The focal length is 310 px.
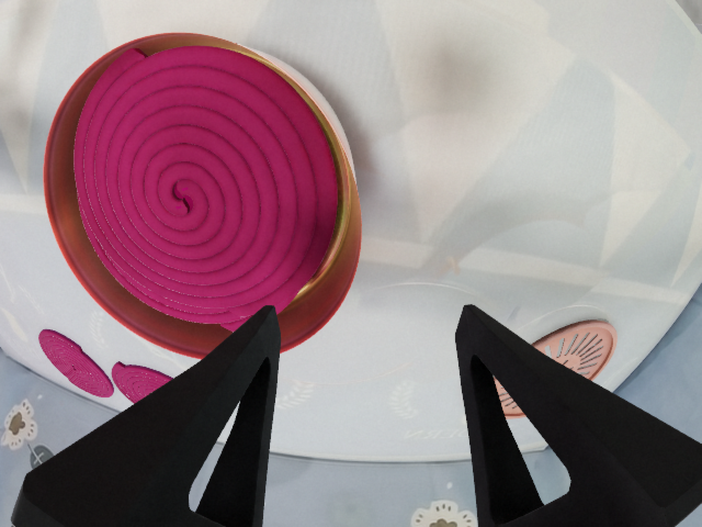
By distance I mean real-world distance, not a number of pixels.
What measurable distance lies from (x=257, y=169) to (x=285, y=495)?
379mm

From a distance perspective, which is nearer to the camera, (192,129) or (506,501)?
(506,501)

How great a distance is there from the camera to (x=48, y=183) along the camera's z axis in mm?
96

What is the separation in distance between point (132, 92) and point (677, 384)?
55.9 cm

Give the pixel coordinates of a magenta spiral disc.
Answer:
(85, 370)

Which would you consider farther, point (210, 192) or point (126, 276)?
point (126, 276)

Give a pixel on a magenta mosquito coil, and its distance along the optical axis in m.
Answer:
(154, 147), 0.098 m

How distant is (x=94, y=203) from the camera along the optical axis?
109 mm

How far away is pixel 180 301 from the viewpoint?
0.463 feet

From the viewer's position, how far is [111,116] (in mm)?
89

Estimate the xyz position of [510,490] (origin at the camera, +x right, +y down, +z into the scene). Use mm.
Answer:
(41, 59, 58)

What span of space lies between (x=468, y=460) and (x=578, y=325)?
0.974 feet

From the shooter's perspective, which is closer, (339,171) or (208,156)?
(208,156)

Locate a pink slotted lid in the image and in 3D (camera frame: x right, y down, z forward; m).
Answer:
(593, 328), at (0.230, 0.062, 0.228)

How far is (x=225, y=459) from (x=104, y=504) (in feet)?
0.165

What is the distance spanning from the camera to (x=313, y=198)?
0.113m

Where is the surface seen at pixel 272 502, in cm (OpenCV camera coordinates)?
(-9.5, 29.0, 29.3)

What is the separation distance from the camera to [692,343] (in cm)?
20.8

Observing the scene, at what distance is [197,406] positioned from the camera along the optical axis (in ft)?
0.135

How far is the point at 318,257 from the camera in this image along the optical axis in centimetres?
12.7
